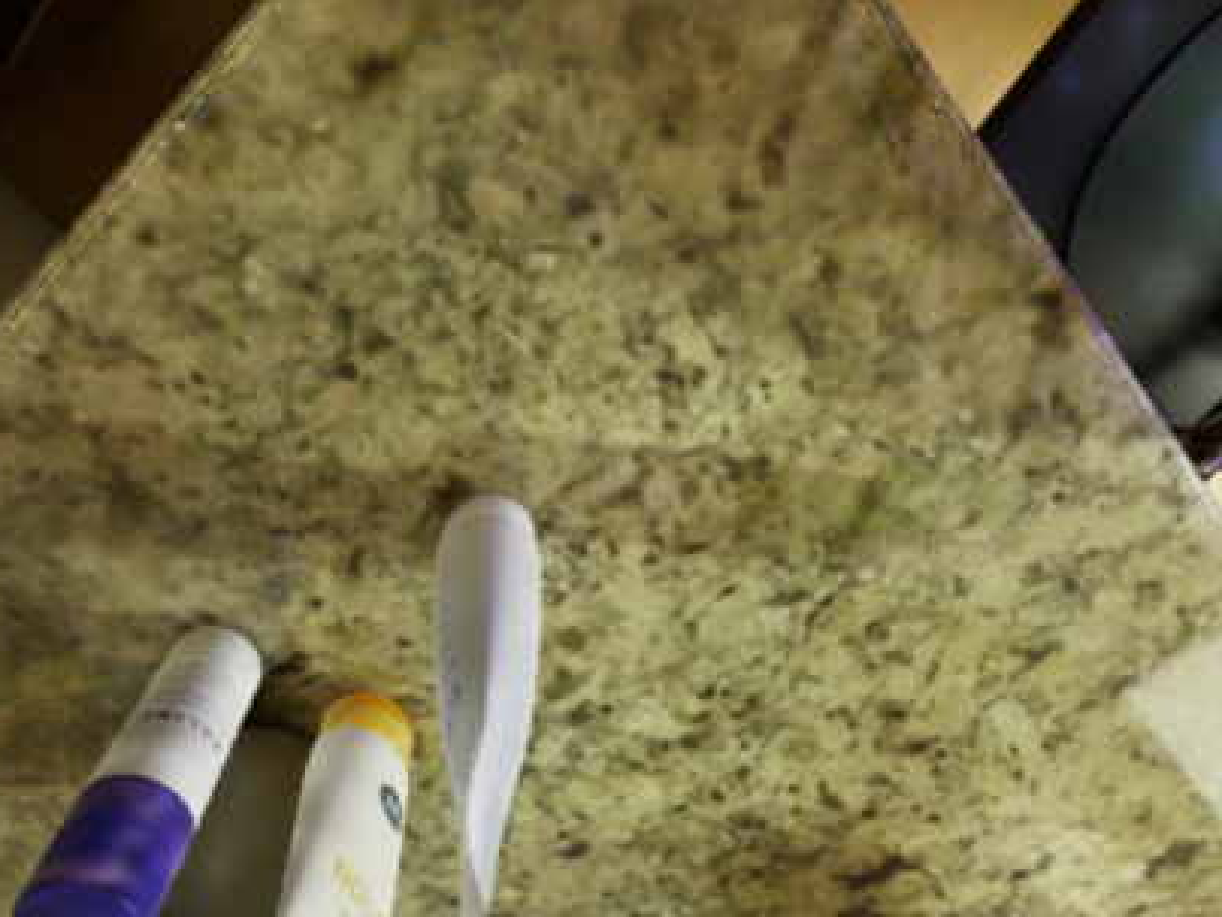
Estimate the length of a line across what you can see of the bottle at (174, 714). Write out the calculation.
Actual span ≈ 3.3 cm
Endpoints: (139, 699), (232, 740)
Span in the image = √((232 - 139)² + (740 - 699)²) = 102 px
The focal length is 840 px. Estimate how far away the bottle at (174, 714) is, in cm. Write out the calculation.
Depth = focal length · actual span / span in the image = 840 · 3.3 / 102 = 27.2 cm
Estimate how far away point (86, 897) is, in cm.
20.9
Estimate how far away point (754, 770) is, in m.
0.35
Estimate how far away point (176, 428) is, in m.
0.29
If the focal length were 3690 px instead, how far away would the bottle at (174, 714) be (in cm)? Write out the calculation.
Depth = focal length · actual span / span in the image = 3690 · 3.3 / 102 = 119.4 cm
